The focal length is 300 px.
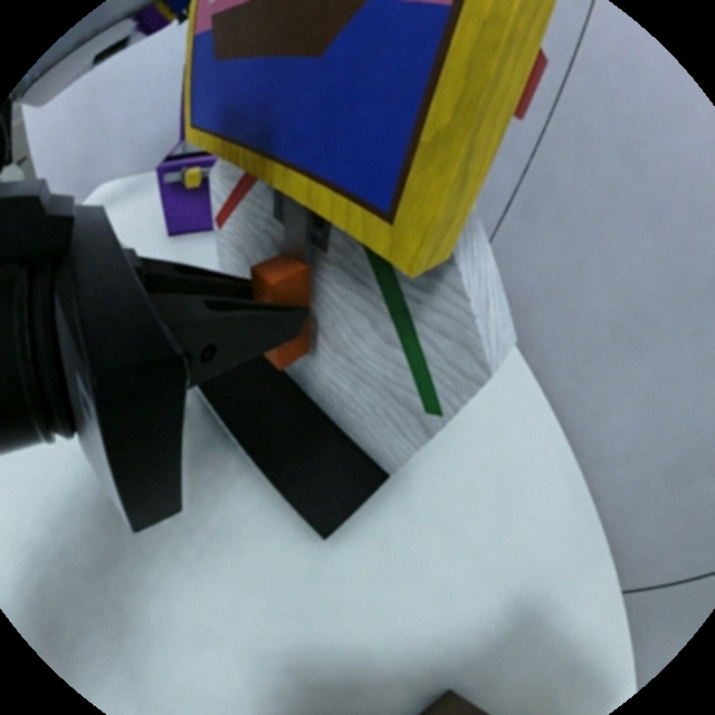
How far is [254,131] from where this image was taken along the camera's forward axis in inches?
2.58

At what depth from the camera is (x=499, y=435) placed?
218 mm

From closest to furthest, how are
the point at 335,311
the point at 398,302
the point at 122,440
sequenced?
the point at 122,440
the point at 398,302
the point at 335,311

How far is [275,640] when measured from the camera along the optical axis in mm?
110

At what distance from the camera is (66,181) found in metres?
0.352

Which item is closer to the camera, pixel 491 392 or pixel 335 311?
pixel 335 311

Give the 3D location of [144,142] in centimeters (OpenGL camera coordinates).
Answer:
(-42.0, 42.4, -37.9)

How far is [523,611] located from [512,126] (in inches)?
17.35

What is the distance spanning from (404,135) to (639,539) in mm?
314

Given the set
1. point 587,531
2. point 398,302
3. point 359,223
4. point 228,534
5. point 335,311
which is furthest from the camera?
point 587,531

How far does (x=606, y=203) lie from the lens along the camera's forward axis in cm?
16.2

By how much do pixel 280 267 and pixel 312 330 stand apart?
0.041 metres

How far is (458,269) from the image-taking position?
0.073m

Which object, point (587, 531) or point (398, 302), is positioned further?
point (587, 531)

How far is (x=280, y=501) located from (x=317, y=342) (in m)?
0.099

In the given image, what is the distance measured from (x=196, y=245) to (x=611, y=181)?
0.413 meters

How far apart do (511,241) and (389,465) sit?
26.5cm

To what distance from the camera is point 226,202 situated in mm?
142

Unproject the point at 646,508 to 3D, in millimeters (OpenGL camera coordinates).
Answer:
(234, -123, -140)

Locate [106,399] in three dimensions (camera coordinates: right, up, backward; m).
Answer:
(-0.032, -0.005, -0.029)

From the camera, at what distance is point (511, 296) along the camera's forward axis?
29.4 centimetres

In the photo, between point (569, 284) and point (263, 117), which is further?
point (569, 284)

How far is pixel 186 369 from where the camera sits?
4.0 centimetres
